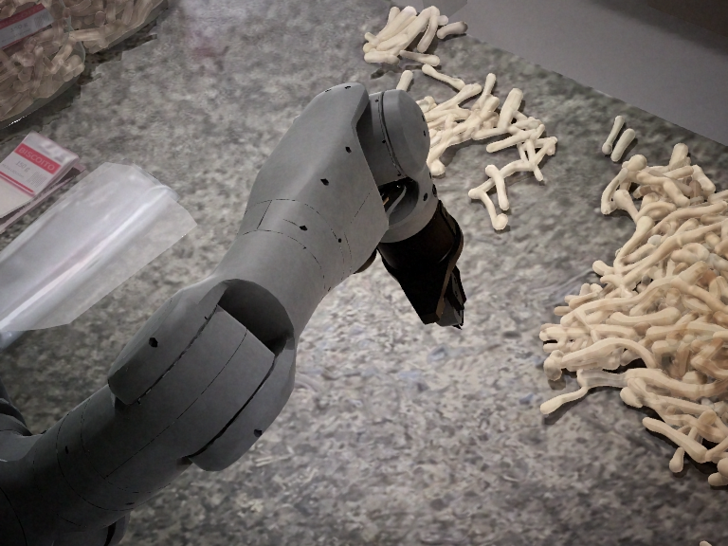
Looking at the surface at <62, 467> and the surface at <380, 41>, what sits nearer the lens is the surface at <62, 467>.
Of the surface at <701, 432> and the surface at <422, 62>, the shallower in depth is the surface at <701, 432>.
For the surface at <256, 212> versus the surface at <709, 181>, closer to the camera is the surface at <256, 212>.
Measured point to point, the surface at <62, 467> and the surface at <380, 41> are 1.28 m apart.
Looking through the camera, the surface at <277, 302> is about 1.59 m away.
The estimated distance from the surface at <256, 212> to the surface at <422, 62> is 1.14 m.
